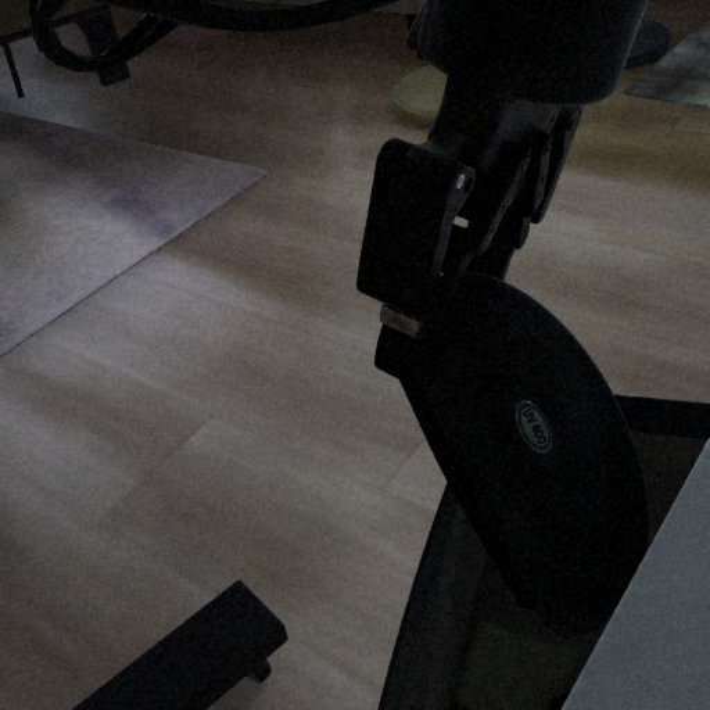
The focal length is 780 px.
true distance the spot at (344, 96) to the spot at (584, 609): 1.98 m.
the spot at (118, 229) depth (from camera): 1.66 m.
the spot at (653, 373) / the spot at (35, 192) distance: 1.46 m.
measured depth of the spot at (653, 373): 1.14 m.
the spot at (584, 609) camera range: 0.31 m.
